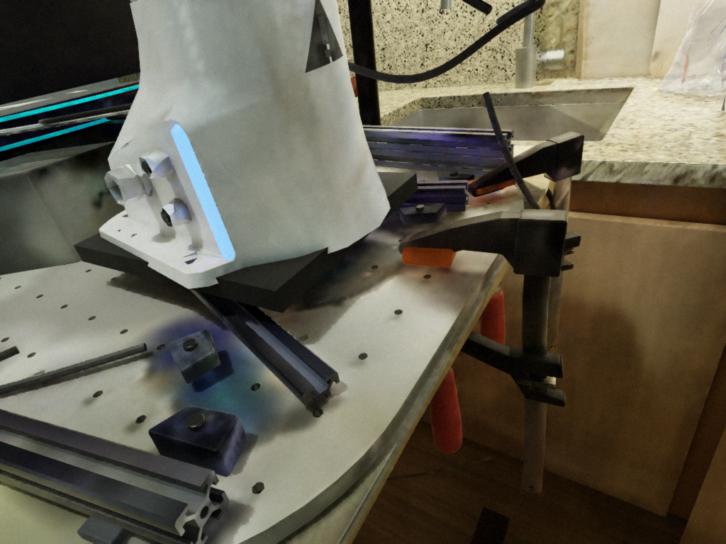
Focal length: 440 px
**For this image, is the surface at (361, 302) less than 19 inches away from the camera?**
yes

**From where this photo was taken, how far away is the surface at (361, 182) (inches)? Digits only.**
10.5

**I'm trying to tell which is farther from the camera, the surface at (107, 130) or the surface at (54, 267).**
surface at (107, 130)

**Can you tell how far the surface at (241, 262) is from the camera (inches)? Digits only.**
9.8

